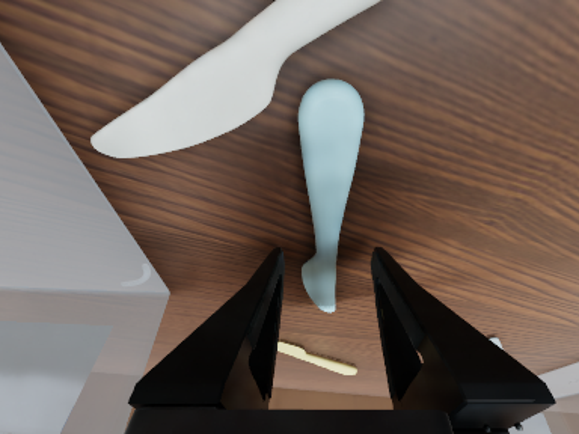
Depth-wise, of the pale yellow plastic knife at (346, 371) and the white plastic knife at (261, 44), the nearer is the white plastic knife.
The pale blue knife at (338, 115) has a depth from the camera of 8.2 cm.
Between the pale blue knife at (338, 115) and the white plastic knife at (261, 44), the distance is 2.9 cm.
